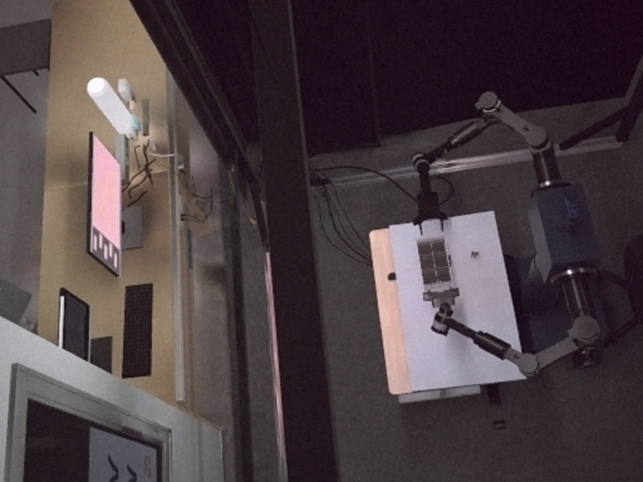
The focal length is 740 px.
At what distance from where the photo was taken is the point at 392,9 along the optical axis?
134.41 inches

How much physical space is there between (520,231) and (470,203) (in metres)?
0.32

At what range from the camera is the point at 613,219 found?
13.198 feet

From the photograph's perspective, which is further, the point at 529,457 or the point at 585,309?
the point at 529,457

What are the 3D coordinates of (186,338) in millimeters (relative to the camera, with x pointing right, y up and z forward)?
(-660, -476, 3614)

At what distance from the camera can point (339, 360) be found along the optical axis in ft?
12.95

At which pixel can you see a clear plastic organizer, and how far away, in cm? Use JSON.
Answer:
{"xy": [428, 251], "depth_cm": 334.2}

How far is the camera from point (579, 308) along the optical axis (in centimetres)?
268.5

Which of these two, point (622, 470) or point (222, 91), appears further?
point (222, 91)

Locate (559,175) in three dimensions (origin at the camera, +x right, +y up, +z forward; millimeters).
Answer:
(935, 259, 2905)

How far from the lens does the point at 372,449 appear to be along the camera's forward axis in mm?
3749

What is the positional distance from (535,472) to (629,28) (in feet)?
7.39

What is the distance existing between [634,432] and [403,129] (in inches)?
80.49

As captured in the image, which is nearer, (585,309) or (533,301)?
(585,309)

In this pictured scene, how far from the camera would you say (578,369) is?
12.184 feet

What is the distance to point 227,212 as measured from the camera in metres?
4.38

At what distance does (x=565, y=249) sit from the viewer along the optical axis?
8.936ft

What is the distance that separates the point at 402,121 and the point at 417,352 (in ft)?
5.08
